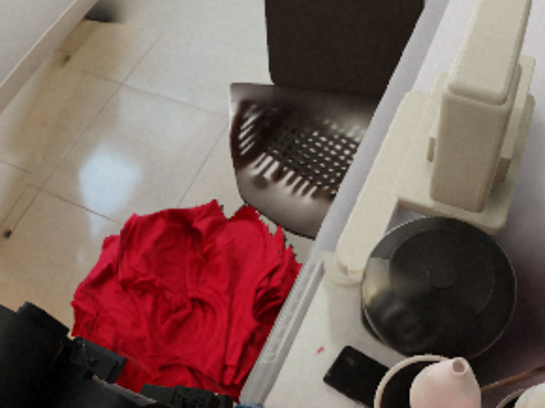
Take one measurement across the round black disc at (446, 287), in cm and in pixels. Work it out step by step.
Physical span ≈ 23.7 cm
Endpoints: (362, 285), (516, 290)
Span in pixels = √((516 − 362)² + (290 − 285)²) = 154 px
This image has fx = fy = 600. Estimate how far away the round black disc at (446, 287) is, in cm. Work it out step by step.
Depth = focal length × physical span ÷ span in pixels = 600 × 23.7 ÷ 154 = 92.3 cm
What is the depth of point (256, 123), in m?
1.566
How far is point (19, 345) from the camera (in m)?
0.394
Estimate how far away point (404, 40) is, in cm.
143.1
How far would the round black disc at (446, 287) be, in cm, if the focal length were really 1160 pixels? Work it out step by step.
Depth = focal length × physical span ÷ span in pixels = 1160 × 23.7 ÷ 154 = 178.5 cm
